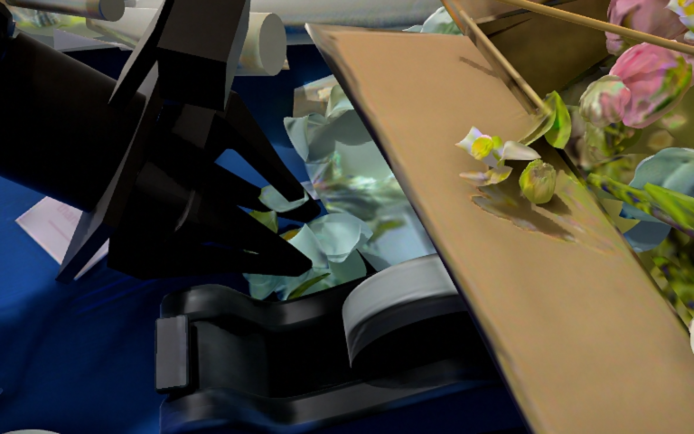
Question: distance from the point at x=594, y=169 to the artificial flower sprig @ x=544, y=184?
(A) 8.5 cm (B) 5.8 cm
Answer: (A) 8.5 cm

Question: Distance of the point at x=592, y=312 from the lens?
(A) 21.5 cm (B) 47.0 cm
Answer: (A) 21.5 cm

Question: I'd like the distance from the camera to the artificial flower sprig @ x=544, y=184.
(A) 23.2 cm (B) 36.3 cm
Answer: (A) 23.2 cm

